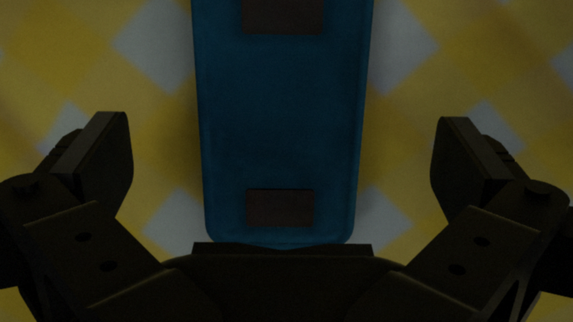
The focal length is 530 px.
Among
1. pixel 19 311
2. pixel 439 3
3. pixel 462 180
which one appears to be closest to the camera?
pixel 462 180

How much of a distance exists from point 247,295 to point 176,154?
0.135m

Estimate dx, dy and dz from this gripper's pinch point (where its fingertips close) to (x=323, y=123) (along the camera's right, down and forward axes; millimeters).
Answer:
(13, -5, 22)

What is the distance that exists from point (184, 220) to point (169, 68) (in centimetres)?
6.5

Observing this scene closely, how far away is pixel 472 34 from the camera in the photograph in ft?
0.613

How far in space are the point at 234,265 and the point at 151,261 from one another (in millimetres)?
14

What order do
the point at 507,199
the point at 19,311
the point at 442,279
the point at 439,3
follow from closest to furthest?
the point at 442,279 < the point at 507,199 < the point at 439,3 < the point at 19,311

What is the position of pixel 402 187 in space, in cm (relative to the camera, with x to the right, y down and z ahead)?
(4.7, 1.1, 21.5)

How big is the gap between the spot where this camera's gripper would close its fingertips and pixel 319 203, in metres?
0.044

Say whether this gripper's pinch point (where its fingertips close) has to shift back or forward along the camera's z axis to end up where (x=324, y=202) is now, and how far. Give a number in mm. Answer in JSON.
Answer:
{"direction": "forward", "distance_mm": 36}

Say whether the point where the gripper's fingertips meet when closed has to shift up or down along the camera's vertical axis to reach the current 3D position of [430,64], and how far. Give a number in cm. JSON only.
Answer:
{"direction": "up", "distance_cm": 2.7}

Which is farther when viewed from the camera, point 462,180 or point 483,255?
point 462,180

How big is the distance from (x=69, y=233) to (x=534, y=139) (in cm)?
17.9

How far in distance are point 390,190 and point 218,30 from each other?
9.7 centimetres

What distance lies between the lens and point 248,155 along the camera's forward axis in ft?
0.599

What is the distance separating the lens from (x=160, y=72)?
0.193 meters

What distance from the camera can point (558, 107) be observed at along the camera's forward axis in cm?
19.9

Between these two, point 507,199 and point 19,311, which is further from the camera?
point 19,311

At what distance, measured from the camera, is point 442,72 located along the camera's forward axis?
0.193m

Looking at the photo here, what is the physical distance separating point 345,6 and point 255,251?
95mm

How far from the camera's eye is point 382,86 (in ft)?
0.640

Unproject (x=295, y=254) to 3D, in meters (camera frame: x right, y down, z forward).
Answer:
(0.001, 0.016, 0.091)

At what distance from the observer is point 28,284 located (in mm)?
108

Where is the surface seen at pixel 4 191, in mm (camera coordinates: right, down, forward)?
(-54, 6, 103)

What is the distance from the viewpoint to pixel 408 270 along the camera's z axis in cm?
7.7

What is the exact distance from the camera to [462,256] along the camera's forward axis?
80 millimetres
